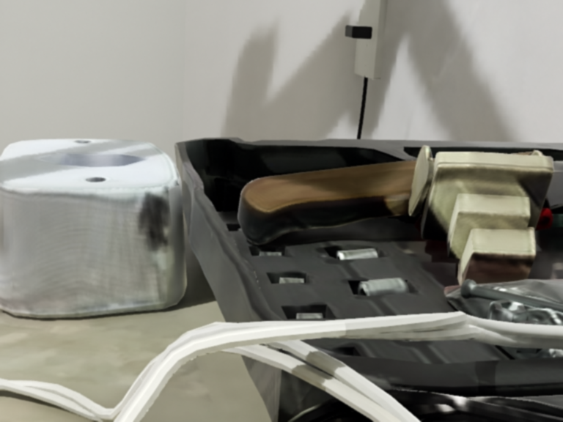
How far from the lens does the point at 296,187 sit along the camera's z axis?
0.336m

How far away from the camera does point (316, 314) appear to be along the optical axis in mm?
264

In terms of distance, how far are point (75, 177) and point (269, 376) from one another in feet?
0.448

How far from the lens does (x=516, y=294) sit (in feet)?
0.839

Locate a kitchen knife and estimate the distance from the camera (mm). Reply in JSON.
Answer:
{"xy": [259, 203], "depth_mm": 327}

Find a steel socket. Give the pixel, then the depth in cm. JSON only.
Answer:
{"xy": [398, 286], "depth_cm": 28.7}

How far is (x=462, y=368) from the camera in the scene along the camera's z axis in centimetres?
16.7

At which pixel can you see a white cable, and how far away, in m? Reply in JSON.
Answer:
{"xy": [449, 327], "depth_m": 0.144}

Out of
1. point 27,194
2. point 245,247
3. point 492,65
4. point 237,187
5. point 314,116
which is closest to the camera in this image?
point 27,194

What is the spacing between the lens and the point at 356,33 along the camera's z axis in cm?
106.7

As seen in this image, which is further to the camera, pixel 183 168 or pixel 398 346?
pixel 183 168

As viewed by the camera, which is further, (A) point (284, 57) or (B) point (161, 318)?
(A) point (284, 57)

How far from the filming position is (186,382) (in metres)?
0.246

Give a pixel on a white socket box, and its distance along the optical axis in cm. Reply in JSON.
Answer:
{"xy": [129, 197], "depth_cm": 28.1}

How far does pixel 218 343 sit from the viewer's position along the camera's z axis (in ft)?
0.432

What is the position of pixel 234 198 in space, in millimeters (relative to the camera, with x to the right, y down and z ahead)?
(-22, -6, 388)

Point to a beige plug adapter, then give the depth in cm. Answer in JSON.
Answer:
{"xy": [464, 190], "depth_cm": 30.6}

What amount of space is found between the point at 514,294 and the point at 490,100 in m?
0.623

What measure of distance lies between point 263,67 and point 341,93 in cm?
35.3

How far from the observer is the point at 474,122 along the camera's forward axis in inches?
34.40

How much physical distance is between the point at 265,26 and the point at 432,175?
122.6 centimetres

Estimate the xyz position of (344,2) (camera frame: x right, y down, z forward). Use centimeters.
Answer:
(8.8, -29.4, 117.0)
